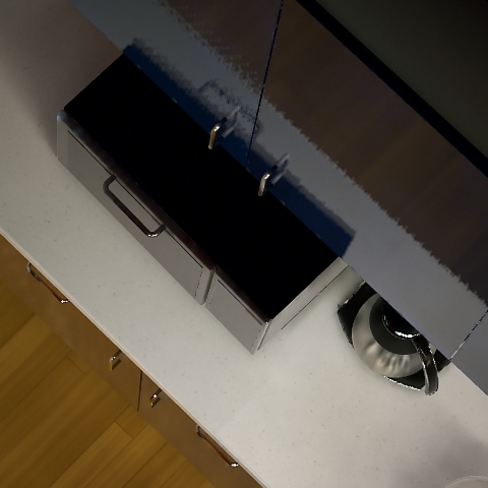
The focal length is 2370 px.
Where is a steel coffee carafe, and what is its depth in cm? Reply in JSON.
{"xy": [373, 352], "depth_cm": 413.8}
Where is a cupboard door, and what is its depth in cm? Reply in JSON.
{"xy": [388, 212], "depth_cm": 331.1}
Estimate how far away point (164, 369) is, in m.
4.232
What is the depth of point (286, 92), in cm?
324.8
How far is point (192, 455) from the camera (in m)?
4.843
